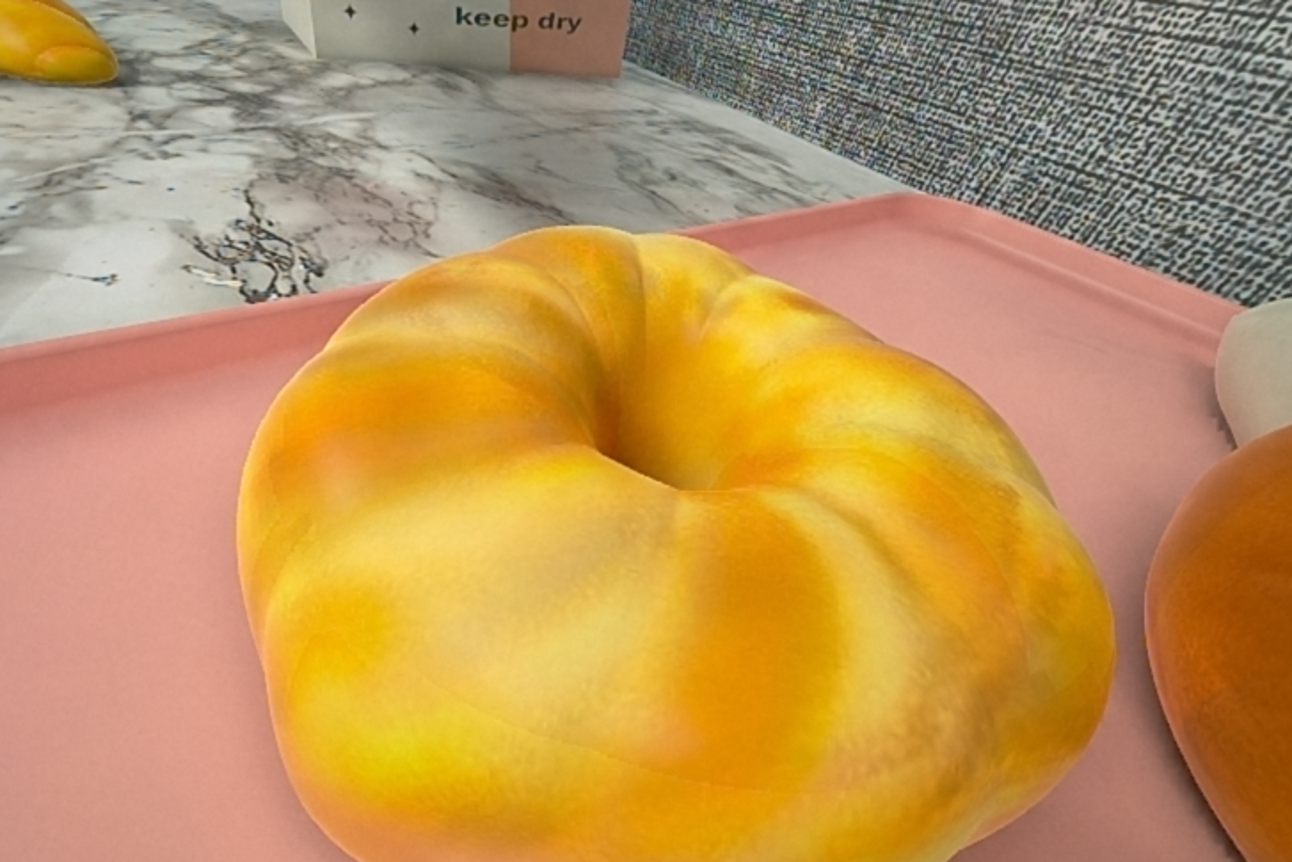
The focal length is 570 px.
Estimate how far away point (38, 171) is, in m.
0.161
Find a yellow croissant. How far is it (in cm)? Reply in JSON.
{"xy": [4, 39], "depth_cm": 20.9}
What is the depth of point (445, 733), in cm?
3.7
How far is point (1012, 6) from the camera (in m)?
0.303
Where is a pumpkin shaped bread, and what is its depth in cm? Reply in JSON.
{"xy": [576, 674], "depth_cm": 3.8}
